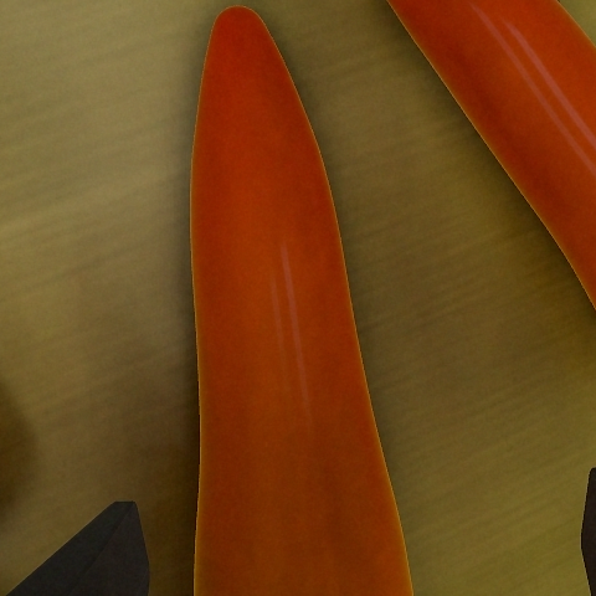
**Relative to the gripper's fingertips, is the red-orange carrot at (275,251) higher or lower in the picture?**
Higher

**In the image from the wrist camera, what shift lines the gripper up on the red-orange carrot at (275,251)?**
Left 14 millimetres, up 15 millimetres

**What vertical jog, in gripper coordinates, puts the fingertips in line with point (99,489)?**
Down 40 millimetres

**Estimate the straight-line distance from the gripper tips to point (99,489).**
About 84 millimetres

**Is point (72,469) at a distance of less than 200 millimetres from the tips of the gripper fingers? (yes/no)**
Yes

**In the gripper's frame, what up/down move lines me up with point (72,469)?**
Down 35 millimetres

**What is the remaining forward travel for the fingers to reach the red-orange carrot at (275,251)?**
About 51 millimetres

